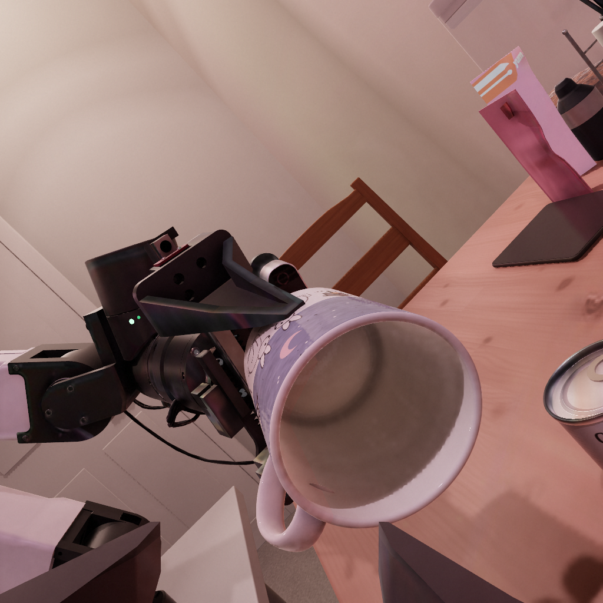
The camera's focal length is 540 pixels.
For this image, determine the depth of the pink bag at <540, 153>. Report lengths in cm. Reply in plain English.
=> The pink bag at <540, 153> appears at a camera distance of 64.8 cm.
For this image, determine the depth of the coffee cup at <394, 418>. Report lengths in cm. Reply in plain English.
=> The coffee cup at <394, 418> appears at a camera distance of 24.1 cm.
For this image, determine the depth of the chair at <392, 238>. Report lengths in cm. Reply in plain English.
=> The chair at <392, 238> appears at a camera distance of 131.1 cm.
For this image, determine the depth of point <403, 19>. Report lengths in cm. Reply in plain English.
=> Point <403, 19> appears at a camera distance of 104.4 cm.
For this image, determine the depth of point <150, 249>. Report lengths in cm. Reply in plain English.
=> Point <150, 249> appears at a camera distance of 27.4 cm.
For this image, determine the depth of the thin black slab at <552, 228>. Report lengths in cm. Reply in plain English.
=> The thin black slab at <552, 228> appears at a camera distance of 63.7 cm.
